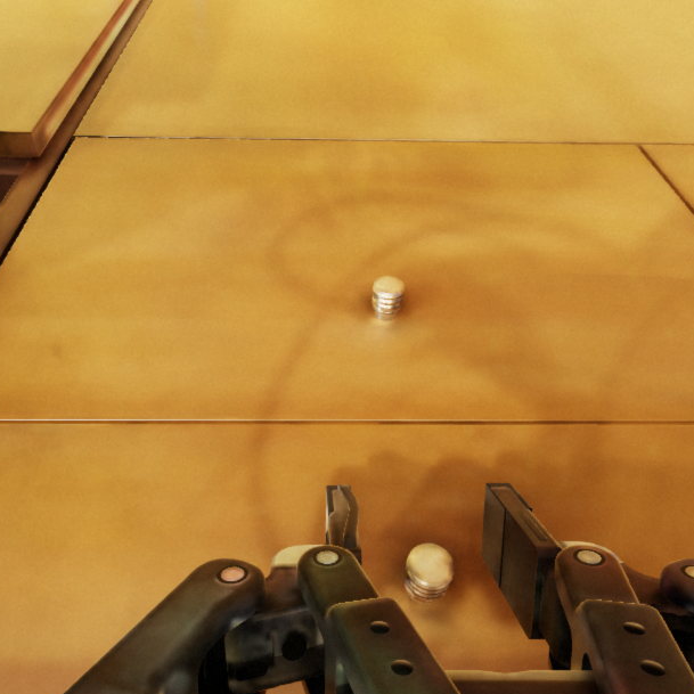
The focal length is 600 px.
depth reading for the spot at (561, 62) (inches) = 20
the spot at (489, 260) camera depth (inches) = 12
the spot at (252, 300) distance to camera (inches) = 10
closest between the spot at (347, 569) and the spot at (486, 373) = spot at (347, 569)
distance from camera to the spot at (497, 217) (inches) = 13
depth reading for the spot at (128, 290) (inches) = 10
